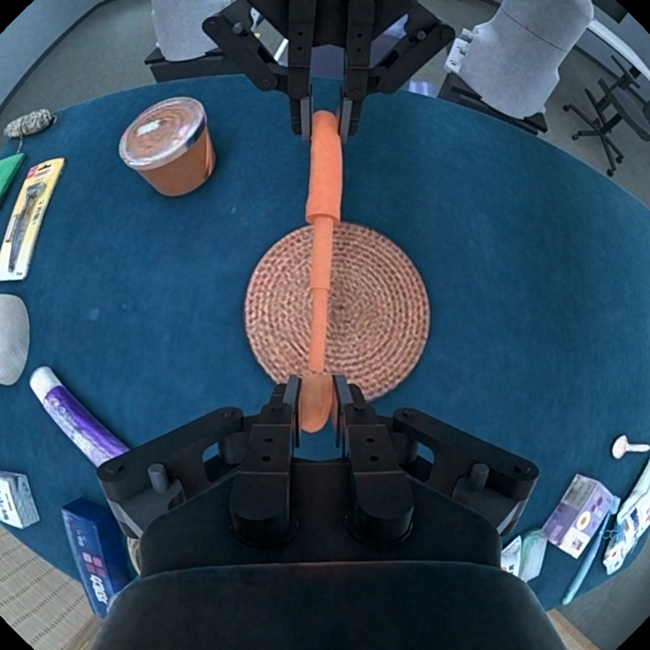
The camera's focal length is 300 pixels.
Which has the larger distance to the camera, the purple toothpaste tube at (92, 444) or the yellow razor package at (36, 194)? Use a full sentence.
Between the purple toothpaste tube at (92, 444) and the yellow razor package at (36, 194), the greater distance from the camera belongs to the yellow razor package.
Taking 10 cm as the threshold, is the brown container at (199, 160) beyond it from the camera?
Yes
Now find how far the spot at pixel (127, 145) is from the yellow razor package at (36, 194). Use a full sentence.
Measured in 3D, the distance from the yellow razor package at (36, 194) to the spot at pixel (127, 145) is 22.7 cm.
In this photo, does the spot at pixel (464, 448) lie less than 4 cm from the point the shot was taken from?
No
Tell me whether the spot at pixel (313, 408) is closer to the camera than the spot at pixel (164, 325).
Yes
The brown container at (199, 160) from the purple toothpaste tube at (92, 444), distance? Use a full sentence.
Measured point to point, the brown container at (199, 160) and the purple toothpaste tube at (92, 444) are 28.8 cm apart.
More than 10 cm between the camera and the spot at pixel (127, 145)?
Yes
